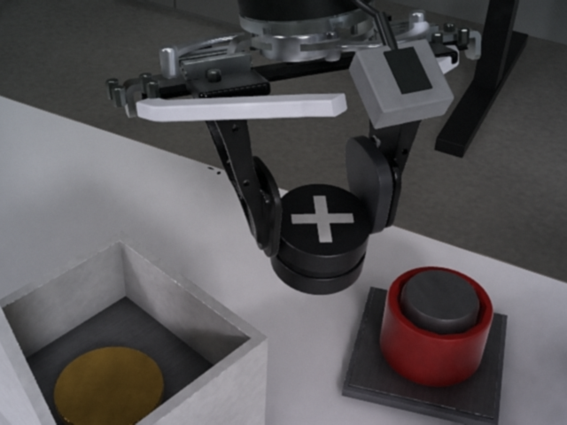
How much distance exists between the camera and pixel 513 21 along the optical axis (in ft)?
6.887

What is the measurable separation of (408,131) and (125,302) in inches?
7.69

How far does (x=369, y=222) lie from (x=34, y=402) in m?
0.180

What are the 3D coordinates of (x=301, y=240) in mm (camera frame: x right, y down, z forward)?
(9, 13, 399)

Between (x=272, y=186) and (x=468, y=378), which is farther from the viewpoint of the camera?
(x=468, y=378)

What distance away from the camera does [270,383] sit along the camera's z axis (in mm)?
502

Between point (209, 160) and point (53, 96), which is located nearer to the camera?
point (209, 160)

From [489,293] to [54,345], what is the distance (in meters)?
0.284

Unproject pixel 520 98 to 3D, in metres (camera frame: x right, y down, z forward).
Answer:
(0.620, -0.298, 2.210)

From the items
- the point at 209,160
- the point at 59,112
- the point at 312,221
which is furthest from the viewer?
the point at 59,112

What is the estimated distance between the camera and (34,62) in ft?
7.385

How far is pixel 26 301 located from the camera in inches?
16.93

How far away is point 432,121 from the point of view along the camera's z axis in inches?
82.91

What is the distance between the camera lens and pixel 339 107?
1.020ft

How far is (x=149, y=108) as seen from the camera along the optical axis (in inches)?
13.23

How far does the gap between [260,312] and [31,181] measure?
0.219m

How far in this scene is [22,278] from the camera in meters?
0.563
